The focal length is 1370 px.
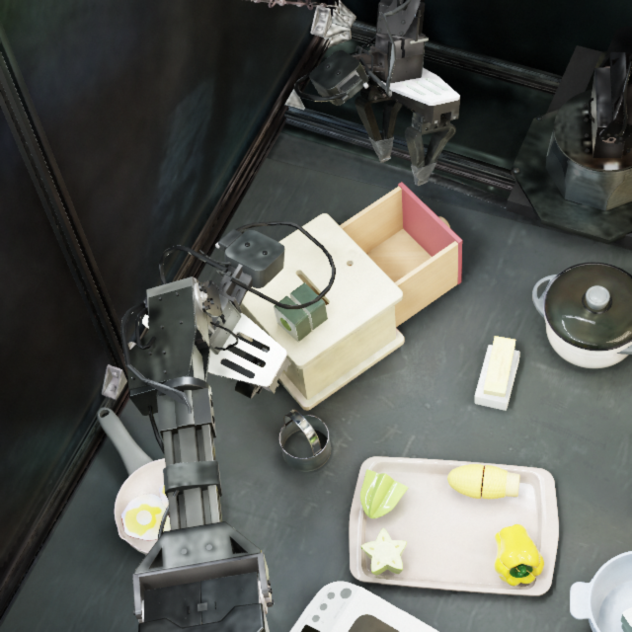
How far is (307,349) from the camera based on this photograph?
4.973ft

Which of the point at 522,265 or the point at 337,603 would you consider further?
the point at 522,265

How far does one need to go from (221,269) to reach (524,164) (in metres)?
0.556

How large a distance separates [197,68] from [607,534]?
0.697m

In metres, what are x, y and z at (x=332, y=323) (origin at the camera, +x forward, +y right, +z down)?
(1.531, 0.018, 0.008)

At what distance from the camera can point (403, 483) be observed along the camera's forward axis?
5.051 ft

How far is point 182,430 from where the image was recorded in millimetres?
1140

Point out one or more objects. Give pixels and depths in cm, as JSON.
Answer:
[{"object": "round cookware", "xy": [596, 299], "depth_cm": 154.8}, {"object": "toy fried egg", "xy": [135, 524], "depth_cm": 151.1}, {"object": "yellow block", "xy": [497, 375], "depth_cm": 157.0}, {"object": "round metal kitchenware", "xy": [319, 456], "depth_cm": 154.0}]

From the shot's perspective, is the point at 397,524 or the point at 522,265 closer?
the point at 397,524

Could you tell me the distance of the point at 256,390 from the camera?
1373 millimetres

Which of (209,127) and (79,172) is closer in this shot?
(79,172)

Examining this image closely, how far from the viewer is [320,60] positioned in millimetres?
1880

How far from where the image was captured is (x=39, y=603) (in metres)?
1.504

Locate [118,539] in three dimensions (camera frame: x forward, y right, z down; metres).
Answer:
(1.536, -0.222, 0.251)

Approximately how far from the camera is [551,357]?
1.610 metres

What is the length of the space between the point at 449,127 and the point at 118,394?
494mm

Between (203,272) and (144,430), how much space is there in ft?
0.743

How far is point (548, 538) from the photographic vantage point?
1481 millimetres
